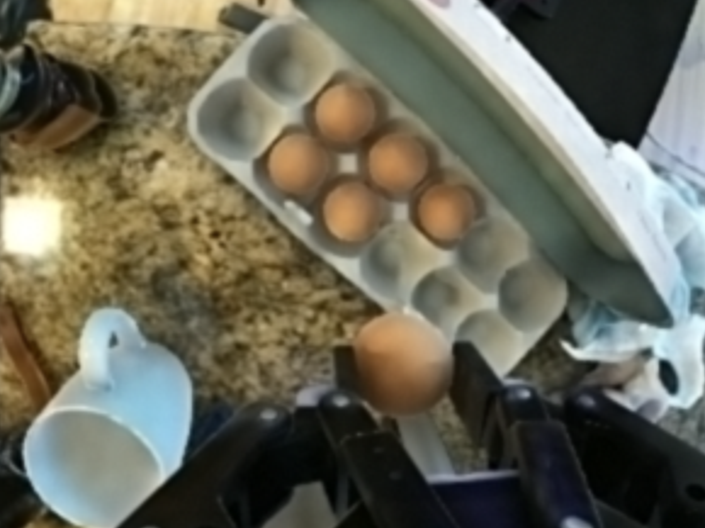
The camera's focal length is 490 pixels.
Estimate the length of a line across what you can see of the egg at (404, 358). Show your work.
Real size ~ 3.6 cm
Endpoints: (395, 312), (415, 415)
Size in the image = sqrt((415 - 395)**2 + (415 - 312)**2) = 105 px
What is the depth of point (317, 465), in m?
0.119
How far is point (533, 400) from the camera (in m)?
0.116
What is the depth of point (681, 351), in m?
0.301
